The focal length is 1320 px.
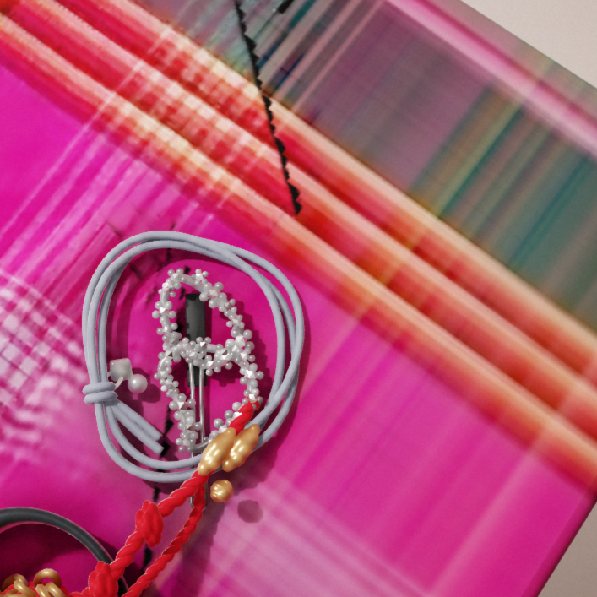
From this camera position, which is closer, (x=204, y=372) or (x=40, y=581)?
(x=40, y=581)

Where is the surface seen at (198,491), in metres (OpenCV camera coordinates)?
(-0.023, 0.043, 0.296)

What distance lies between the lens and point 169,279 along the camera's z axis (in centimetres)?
30.5

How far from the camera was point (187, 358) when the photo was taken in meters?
0.303

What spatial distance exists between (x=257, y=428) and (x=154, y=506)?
0.030 meters

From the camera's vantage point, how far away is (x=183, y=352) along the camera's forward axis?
0.303 metres

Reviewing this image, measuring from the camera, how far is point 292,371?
30.6 centimetres

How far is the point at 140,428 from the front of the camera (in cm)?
30.0

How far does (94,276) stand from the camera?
30.6 cm

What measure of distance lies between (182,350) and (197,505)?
3.5cm

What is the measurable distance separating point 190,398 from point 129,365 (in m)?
0.016

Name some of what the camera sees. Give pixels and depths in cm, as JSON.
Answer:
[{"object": "gray elastic hair tie", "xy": [100, 385], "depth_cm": 29.6}, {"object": "black fitness band", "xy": [2, 516], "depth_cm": 28.4}, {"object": "beaded hair clip", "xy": [195, 318], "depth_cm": 30.9}]

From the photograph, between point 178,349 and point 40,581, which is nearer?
point 40,581

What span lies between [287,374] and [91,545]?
2.33 inches

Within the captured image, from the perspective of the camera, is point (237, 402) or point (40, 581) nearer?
point (40, 581)

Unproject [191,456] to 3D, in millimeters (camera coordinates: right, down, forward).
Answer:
(-25, 36, 303)

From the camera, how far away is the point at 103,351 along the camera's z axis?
11.86 inches

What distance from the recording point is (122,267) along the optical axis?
1.011 feet
